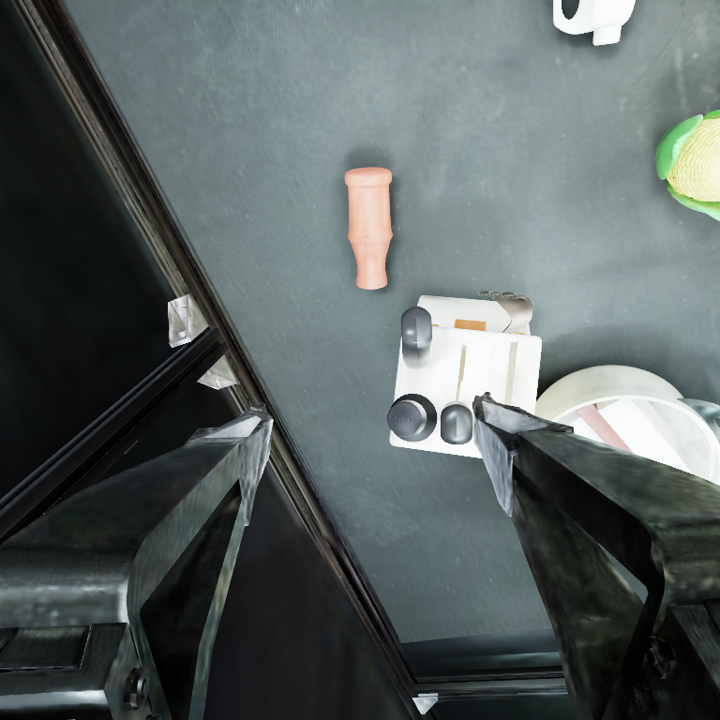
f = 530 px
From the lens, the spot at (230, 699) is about 35 cm away.
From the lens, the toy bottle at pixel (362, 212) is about 33 cm away.
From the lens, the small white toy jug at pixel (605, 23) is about 27 cm away.
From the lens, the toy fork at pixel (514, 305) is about 29 cm away.
